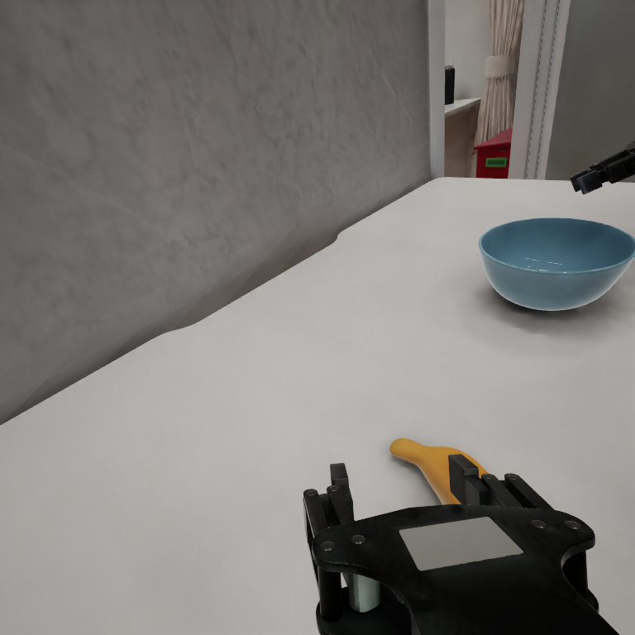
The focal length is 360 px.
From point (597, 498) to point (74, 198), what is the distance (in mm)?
569

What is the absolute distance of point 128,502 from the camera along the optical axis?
0.308 metres

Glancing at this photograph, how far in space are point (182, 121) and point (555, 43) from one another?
4.532ft

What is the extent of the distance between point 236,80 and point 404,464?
1.788 ft

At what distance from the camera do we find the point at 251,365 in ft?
1.425

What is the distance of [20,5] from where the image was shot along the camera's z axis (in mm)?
352

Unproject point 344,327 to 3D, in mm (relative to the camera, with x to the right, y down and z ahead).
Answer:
(34, 12, 467)

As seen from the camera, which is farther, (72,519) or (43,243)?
(43,243)

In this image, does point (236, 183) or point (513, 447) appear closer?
point (513, 447)

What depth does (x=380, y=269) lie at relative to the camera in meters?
0.582

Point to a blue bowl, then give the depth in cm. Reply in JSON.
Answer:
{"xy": [584, 274], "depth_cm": 34.4}

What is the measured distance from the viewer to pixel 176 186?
50.3cm

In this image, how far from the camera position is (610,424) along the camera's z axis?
292 mm

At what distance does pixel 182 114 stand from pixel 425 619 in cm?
56.2

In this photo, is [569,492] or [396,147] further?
[396,147]

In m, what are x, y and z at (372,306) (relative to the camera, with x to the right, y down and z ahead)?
(0.075, -0.015, 0.496)

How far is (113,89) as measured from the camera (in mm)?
423

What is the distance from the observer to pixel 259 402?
380 millimetres
